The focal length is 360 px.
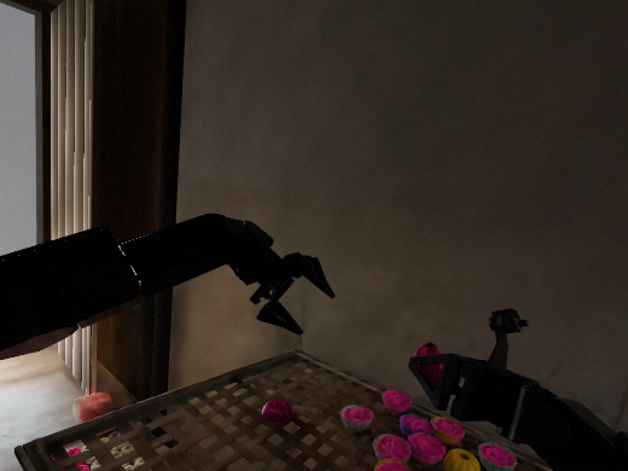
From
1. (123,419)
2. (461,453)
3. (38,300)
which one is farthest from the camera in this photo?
(123,419)

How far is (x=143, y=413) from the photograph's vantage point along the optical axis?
0.683 m

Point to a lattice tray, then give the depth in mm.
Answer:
[41, 460], 555 mm

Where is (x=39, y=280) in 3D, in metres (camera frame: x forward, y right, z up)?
(0.462, -0.322, -0.056)

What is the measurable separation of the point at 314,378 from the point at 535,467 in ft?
1.587

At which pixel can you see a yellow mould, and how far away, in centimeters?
[459, 464], 56.6 centimeters

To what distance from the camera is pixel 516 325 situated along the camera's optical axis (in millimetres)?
406

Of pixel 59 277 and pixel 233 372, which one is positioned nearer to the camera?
pixel 59 277

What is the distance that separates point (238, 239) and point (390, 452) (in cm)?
42.8

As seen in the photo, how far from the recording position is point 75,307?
0.456 meters

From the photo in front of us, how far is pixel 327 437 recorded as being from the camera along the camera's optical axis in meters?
0.652

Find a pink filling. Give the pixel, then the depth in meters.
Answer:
(396,449), 0.585 meters

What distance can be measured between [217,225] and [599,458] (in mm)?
536

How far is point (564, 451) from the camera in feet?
1.035

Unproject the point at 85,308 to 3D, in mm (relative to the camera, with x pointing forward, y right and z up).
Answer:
(466, -274, -91)

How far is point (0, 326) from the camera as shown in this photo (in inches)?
16.48

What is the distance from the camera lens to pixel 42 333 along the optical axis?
434mm

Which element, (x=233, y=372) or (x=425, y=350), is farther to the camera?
(x=233, y=372)

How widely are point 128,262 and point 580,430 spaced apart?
21.74 inches

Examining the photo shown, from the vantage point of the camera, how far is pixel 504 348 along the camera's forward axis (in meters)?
0.419
